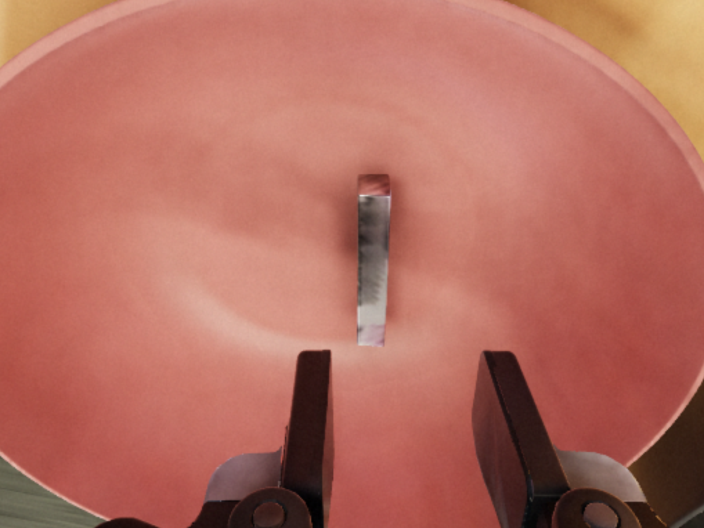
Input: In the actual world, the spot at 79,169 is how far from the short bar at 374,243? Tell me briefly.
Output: The straight-line distance between the spot at 79,169 and the short bar at 374,243 is 8 cm.
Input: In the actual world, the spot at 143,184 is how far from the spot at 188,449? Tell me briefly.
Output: The straight-line distance between the spot at 143,184 and the spot at 188,449 is 9 cm.
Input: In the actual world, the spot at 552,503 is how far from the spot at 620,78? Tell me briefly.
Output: The straight-line distance between the spot at 552,503 and the spot at 620,78 is 7 cm.
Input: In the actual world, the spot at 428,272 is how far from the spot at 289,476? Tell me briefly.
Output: The straight-line distance between the spot at 428,272 and the spot at 289,476 is 11 cm.
